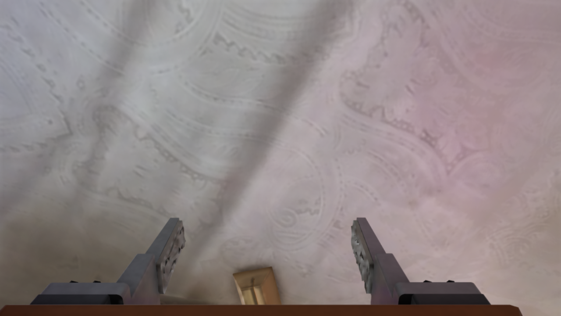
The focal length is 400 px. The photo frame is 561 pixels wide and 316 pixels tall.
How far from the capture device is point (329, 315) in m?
0.11

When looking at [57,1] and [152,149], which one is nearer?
[57,1]

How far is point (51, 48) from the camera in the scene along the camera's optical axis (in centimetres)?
24.6

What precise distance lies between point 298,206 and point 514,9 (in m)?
0.19

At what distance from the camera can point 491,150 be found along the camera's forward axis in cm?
27.7

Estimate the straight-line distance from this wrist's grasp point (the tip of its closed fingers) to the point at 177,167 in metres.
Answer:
0.11

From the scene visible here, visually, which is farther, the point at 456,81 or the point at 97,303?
the point at 456,81

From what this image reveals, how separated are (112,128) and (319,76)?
0.471ft

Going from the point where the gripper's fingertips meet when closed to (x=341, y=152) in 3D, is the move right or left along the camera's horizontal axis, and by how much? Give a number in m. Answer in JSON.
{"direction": "right", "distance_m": 0.049}

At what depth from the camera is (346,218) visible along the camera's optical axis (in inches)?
11.91

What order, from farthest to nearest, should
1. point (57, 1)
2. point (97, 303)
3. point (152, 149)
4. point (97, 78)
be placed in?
1. point (152, 149)
2. point (97, 78)
3. point (57, 1)
4. point (97, 303)

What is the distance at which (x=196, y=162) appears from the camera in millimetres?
281

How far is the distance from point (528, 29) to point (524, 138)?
0.243ft

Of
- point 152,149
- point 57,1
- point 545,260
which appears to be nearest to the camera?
point 57,1

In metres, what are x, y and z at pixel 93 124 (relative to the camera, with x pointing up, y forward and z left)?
(0.022, 0.268, 0.127)

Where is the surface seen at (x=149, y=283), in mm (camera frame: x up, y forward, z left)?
(-49, 155, 51)

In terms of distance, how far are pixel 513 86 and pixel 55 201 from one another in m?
0.33

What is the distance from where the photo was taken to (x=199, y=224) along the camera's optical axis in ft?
1.00

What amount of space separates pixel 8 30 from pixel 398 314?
26.7 cm

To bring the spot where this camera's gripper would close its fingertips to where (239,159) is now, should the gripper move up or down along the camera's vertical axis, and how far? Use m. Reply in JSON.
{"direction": "up", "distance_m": 0.037}

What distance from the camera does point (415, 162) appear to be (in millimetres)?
282

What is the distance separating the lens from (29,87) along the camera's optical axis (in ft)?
0.84

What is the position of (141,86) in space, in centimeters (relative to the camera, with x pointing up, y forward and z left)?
(4.6, 25.6, 9.0)

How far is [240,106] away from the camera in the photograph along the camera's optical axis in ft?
0.86

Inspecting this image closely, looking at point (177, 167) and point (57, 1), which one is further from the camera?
point (177, 167)

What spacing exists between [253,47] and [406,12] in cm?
9.5

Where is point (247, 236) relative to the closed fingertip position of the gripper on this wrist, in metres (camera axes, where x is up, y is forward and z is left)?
(-0.023, 0.108, 0.019)
